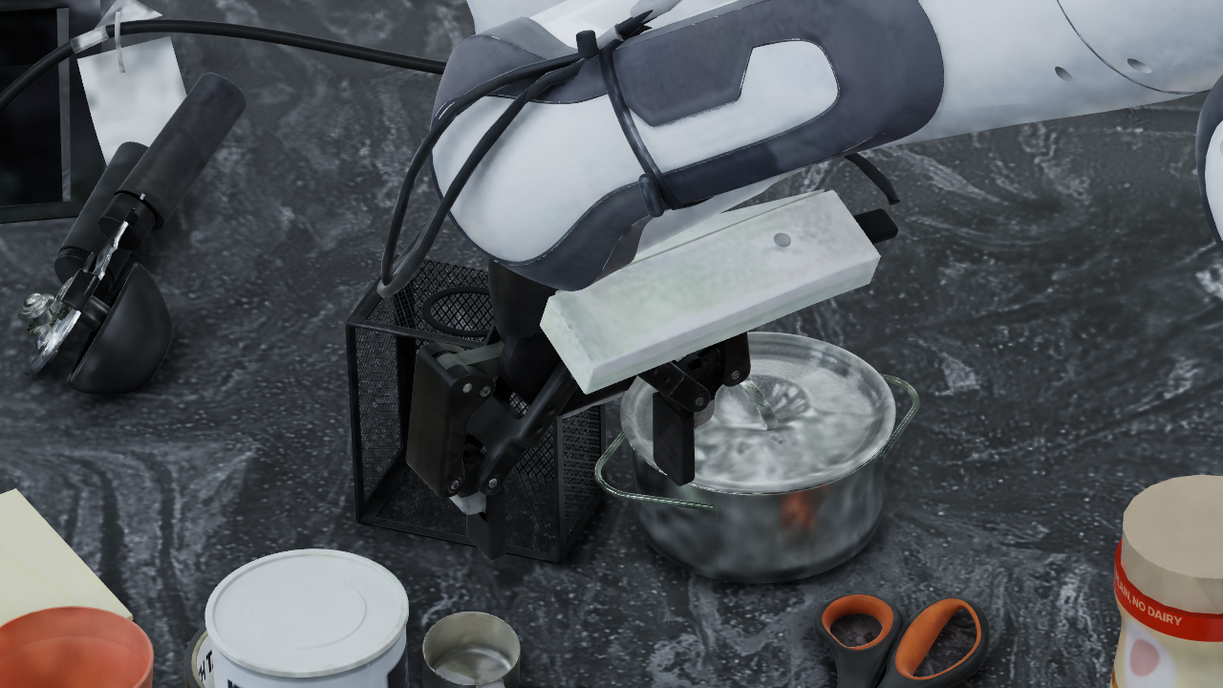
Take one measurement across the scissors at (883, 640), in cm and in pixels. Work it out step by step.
Real size ≈ 7.3 cm
Endpoints: (821, 640), (989, 640)
Apparent size = 989 - 821 = 168 px
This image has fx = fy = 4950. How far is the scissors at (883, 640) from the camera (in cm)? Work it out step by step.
Distance = focal length · real size / apparent size = 4950 · 7.3 / 168 = 215.1 cm
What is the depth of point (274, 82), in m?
2.567
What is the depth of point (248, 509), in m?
2.259
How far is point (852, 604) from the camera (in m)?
2.179
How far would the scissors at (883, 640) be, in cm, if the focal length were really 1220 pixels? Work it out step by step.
Distance = focal length · real size / apparent size = 1220 · 7.3 / 168 = 53.0 cm
